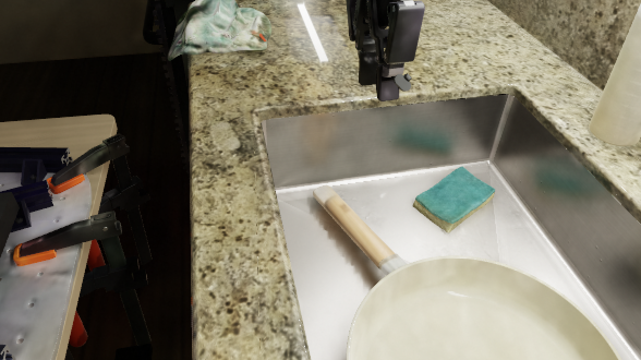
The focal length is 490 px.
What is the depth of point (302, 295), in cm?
61.6
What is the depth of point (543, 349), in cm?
57.0
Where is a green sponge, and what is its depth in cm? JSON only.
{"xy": [462, 190], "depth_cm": 75.7}
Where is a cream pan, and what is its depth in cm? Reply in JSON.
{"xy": [486, 335], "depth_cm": 58.1}
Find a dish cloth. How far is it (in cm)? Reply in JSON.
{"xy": [206, 30], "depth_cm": 80.1}
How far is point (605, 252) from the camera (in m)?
0.603
